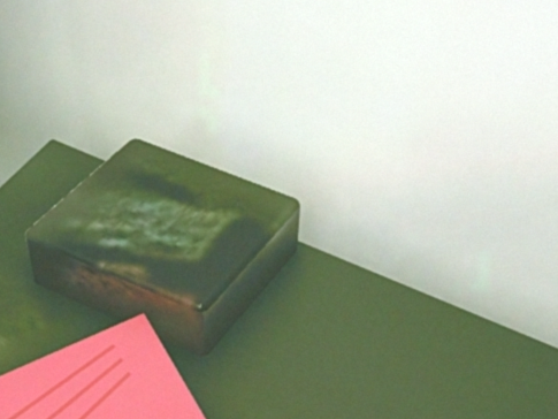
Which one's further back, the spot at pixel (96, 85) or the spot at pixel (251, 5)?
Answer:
The spot at pixel (96, 85)
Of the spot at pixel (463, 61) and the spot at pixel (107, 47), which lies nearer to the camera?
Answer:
The spot at pixel (463, 61)
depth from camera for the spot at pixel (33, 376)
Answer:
552 mm
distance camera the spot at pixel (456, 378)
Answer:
594 mm
